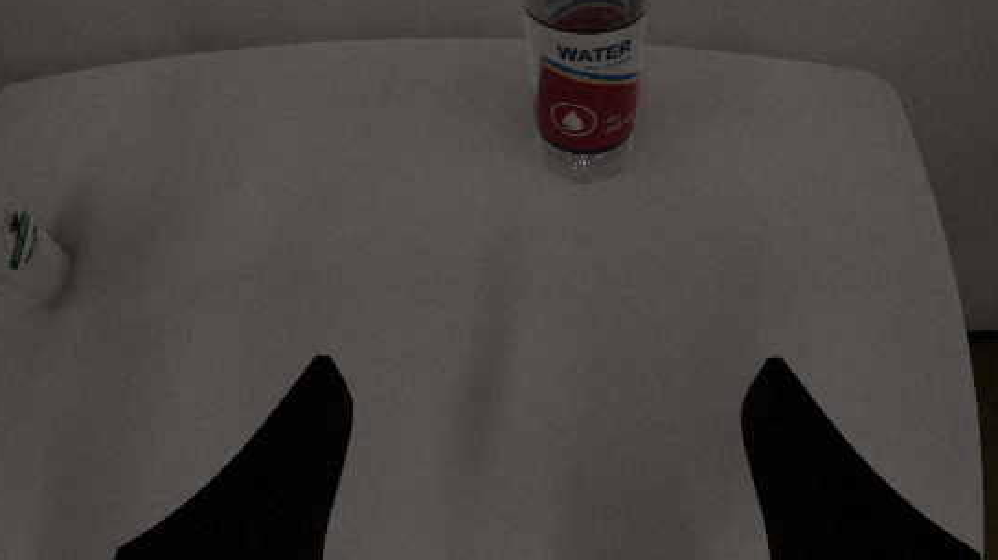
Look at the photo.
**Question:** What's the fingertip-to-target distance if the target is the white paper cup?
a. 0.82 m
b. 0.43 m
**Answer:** b

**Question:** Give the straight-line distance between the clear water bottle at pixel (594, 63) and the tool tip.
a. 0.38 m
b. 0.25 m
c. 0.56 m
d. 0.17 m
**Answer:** d

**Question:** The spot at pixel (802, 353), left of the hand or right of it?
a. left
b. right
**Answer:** b

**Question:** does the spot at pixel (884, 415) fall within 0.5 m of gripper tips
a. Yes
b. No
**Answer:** a

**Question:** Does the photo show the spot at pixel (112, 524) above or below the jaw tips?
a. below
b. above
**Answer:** a

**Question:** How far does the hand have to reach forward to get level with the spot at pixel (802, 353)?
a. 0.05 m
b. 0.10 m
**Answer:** b

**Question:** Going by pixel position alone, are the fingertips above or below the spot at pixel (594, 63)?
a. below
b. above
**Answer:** a

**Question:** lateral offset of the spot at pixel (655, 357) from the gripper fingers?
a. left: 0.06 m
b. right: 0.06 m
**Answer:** b

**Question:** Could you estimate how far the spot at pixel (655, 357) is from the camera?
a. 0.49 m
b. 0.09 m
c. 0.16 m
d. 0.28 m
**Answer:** d

